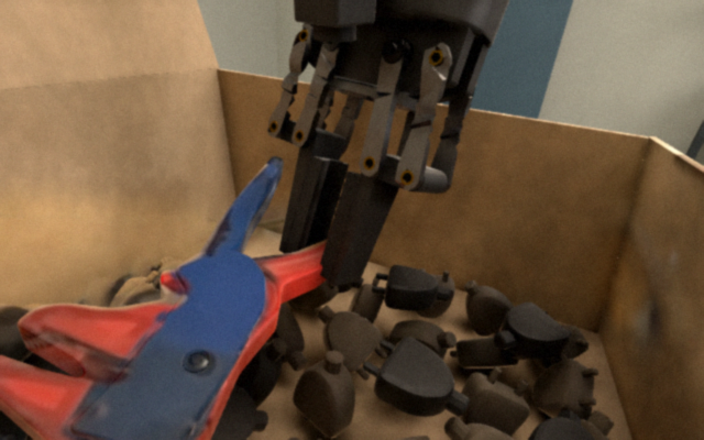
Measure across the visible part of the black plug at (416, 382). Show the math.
True size ≈ 3.8 cm
Endpoints: (386, 360), (461, 416)
Apparent size = √((461 - 386)² + (416 - 360)²) = 94 px
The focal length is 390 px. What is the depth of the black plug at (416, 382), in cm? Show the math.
Depth = focal length · true size / apparent size = 390 · 3.8 / 94 = 15.8 cm
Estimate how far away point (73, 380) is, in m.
0.124
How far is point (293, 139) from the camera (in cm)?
19.5
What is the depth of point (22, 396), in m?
0.117
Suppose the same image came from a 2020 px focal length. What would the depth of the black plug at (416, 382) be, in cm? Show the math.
Depth = focal length · true size / apparent size = 2020 · 3.8 / 94 = 81.7 cm
